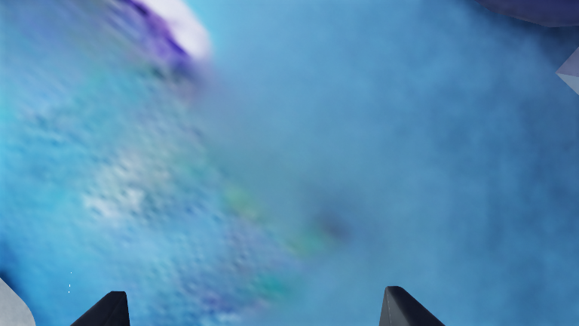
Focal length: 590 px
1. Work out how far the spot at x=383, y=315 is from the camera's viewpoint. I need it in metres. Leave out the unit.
0.113
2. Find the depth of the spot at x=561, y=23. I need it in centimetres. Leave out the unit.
39.2
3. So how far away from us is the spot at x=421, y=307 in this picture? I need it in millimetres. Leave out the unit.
100
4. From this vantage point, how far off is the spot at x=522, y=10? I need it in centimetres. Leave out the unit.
38.2
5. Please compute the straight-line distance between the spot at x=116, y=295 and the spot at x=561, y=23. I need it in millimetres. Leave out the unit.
374
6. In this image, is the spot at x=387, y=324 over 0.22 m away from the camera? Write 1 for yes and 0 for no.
0
